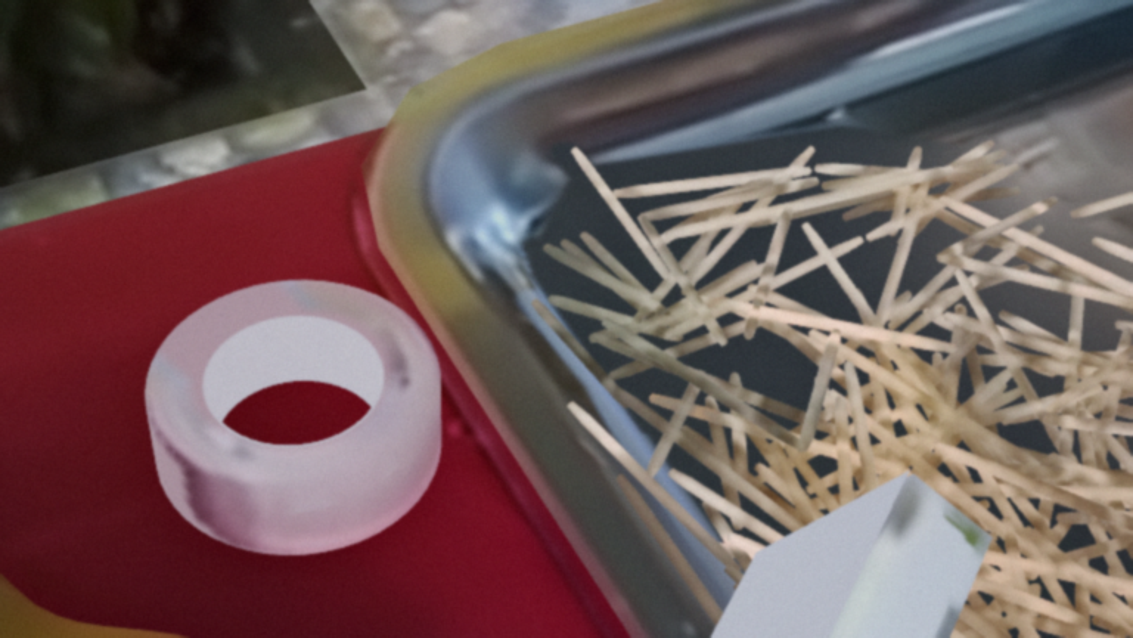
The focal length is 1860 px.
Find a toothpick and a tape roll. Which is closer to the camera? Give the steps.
Toothpick: at (773, 188), depth ~ 32.9 cm
Tape roll: at (325, 492), depth ~ 26.9 cm
Comparison: 26.9 < 32.9
Answer: tape roll
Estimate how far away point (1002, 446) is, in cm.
28.7
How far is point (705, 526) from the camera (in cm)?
28.3
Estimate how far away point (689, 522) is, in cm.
27.5
